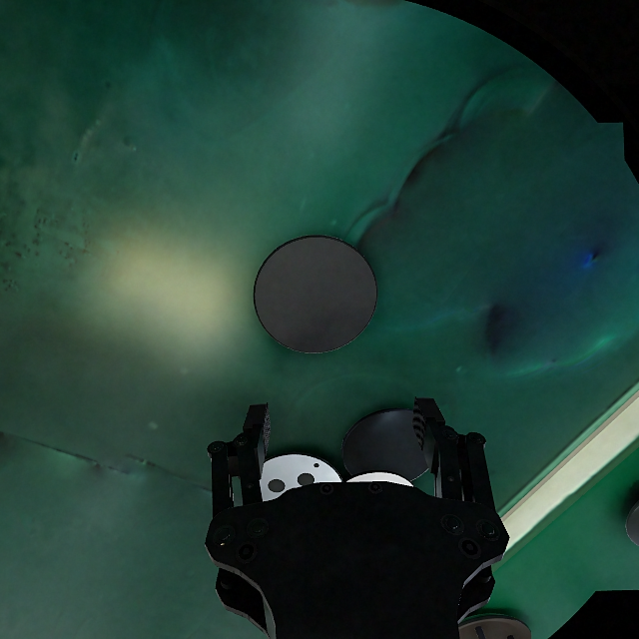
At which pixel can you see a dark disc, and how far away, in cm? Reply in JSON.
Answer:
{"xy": [323, 276], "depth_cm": 17.7}

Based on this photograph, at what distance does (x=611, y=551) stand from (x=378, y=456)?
0.22 m

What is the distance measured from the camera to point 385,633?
0.278 feet

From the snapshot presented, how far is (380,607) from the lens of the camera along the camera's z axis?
9.0 centimetres

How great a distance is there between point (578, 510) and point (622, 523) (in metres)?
0.04

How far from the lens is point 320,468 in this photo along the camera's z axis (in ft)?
0.73

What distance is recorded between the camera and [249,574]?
0.10 meters

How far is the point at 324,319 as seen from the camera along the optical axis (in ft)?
0.61

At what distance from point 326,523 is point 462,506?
0.04m

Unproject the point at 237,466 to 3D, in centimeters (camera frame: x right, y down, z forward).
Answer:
(-3.4, 6.1, 14.8)

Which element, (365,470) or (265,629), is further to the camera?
(365,470)

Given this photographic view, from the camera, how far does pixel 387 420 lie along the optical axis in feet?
0.71

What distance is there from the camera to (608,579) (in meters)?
0.30

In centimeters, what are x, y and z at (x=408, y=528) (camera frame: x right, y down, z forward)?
(2.7, 6.3, 10.8)

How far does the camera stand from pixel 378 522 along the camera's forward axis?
11.0cm

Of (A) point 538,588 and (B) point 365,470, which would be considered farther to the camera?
(A) point 538,588

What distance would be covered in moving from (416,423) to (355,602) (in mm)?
89

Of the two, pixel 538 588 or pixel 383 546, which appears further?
pixel 538 588
